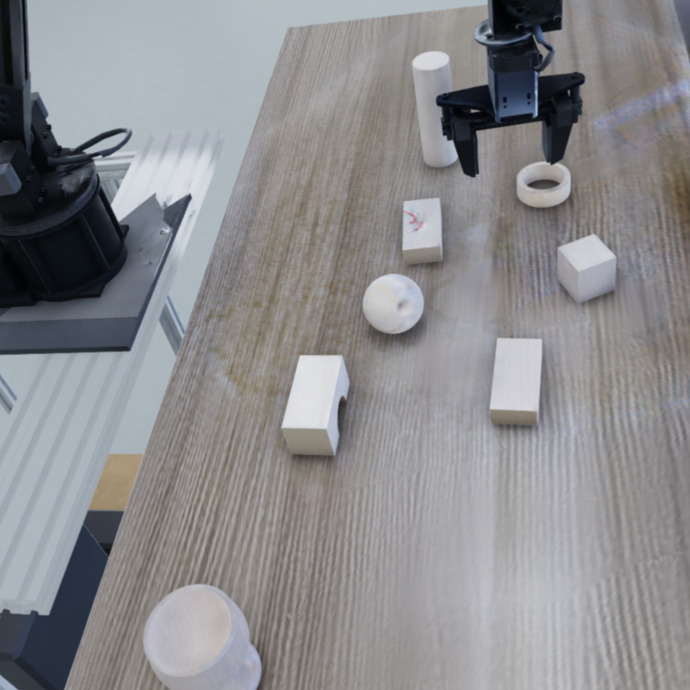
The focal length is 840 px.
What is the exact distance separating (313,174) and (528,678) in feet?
1.565

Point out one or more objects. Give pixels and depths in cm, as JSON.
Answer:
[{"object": "cube", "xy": [591, 258], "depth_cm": 57.6}, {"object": "flat wooden block", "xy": [506, 390], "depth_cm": 53.0}, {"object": "arch", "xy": [312, 377], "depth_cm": 54.7}, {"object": "wooden ball", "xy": [386, 295], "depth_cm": 57.3}, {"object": "goblet", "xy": [214, 677], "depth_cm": 39.8}, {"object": "ring", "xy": [561, 176], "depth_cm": 67.7}]

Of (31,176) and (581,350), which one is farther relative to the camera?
(31,176)

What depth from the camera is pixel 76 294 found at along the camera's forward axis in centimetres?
67.1

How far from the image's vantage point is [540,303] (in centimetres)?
59.8

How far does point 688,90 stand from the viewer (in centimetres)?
74.1

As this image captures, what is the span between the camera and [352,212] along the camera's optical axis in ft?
2.320

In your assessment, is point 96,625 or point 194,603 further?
point 96,625

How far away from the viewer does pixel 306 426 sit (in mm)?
520

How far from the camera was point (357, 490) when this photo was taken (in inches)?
20.34

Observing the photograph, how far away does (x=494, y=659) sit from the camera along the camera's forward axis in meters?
0.432

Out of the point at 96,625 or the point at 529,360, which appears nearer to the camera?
the point at 96,625

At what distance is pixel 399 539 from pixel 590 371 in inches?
6.73

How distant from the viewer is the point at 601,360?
1.815 feet

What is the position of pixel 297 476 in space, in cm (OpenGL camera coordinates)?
(-3.0, -8.3, -53.2)

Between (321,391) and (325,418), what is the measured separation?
23mm

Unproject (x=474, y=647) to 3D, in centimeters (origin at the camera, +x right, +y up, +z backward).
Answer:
(6.7, -15.8, -43.8)

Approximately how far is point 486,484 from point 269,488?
135mm
